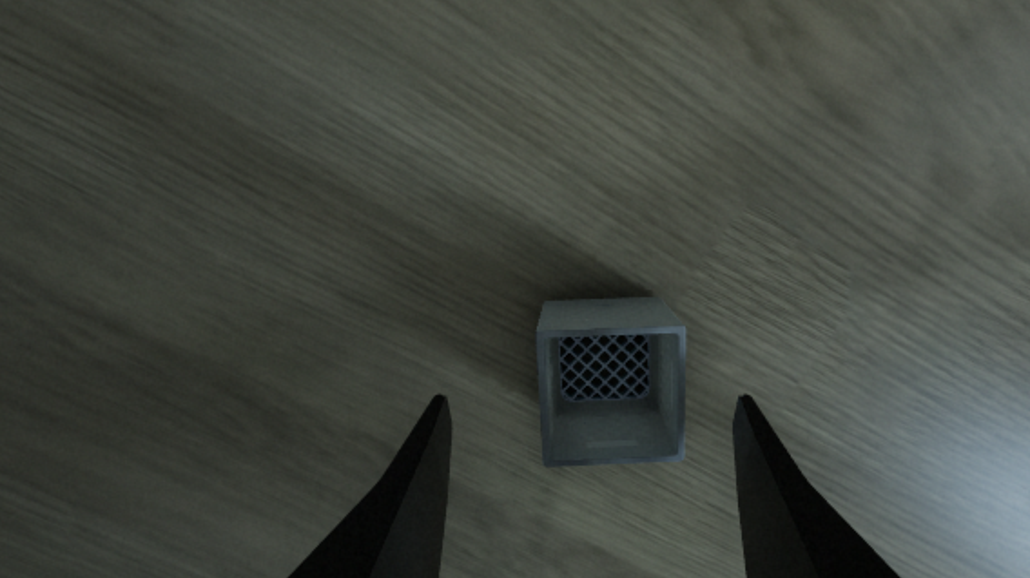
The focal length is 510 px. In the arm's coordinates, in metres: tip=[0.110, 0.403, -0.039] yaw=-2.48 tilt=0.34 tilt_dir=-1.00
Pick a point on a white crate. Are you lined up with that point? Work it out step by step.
White crate: at (568, 421)
Where the gripper would land: (588, 364)
Offset right in the image: about -0.007 m
Offset up in the image: about -0.016 m
Image right, in the arm's axes = (cos(yaw), sin(yaw)) = (cos(-2.48), sin(-2.48)) = (-0.789, -0.614)
Image up, in the arm's axes = (-sin(yaw), cos(yaw)) = (0.614, -0.789)
Move = offset right * image right + offset up * image up = -0.007 * (-0.789, -0.614) + (-0.016) * (0.614, -0.789) = (-0.004, 0.017) m
Goal = tip + move = (0.110, 0.403) + (-0.004, 0.017) = (0.106, 0.420) m
Distance to move = sqrt((-0.004)^2 + 0.017^2) = 0.017 m
Lined up (within 0.02 m)? 0.017 < 0.02, so yes
